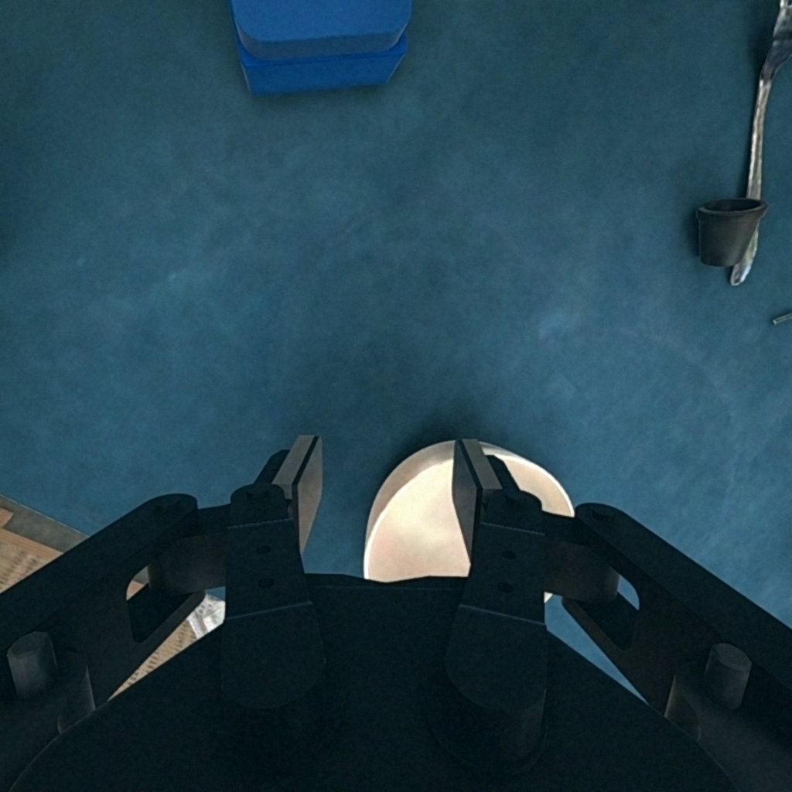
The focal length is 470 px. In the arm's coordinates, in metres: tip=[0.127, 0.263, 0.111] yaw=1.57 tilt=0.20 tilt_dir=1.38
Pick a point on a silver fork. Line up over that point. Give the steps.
Silver fork: at (779, 57)
Going straight down, the gripper lands at: (348, 372)
Gap right in the image: about 0.222 m
Gap up in the image: about 0.164 m
Image right, in the arm's axes = (cos(yaw), sin(yaw)) = (cos(1.57), sin(1.57)) = (0.001, 1.000)
Image up, in the arm's axes = (-sin(yaw), cos(yaw)) = (-1.000, 0.001)
Move = gap right * image right + gap up * image up = 0.222 * (0.001, 1.000) + 0.164 * (-1.000, 0.001) = (-0.164, 0.222) m
Target = tip + move = (0.127, 0.263) + (-0.164, 0.222) = (-0.037, 0.485) m
Distance to move = sqrt((-0.164)^2 + 0.222^2) = 0.276 m
Lined up already (within 0.02 m)? 0.276 >= 0.02, so no
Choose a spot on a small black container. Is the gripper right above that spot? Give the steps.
Small black container: at (728, 242)
Going straight down, the gripper lands at: (348, 372)
Gap right in the image: about 0.204 m
Gap up in the image: about 0.073 m
Image right, in the arm's axes = (cos(yaw), sin(yaw)) = (cos(1.57), sin(1.57)) = (0.001, 1.000)
Image up, in the arm's axes = (-sin(yaw), cos(yaw)) = (-1.000, 0.001)
Move = gap right * image right + gap up * image up = 0.204 * (0.001, 1.000) + 0.073 * (-1.000, 0.001) = (-0.073, 0.204) m
Target = tip + move = (0.127, 0.263) + (-0.073, 0.204) = (0.054, 0.467) m
Distance to move = sqrt((-0.073)^2 + 0.204^2) = 0.217 m
Lined up (within 0.02 m)? 0.217 >= 0.02, so no
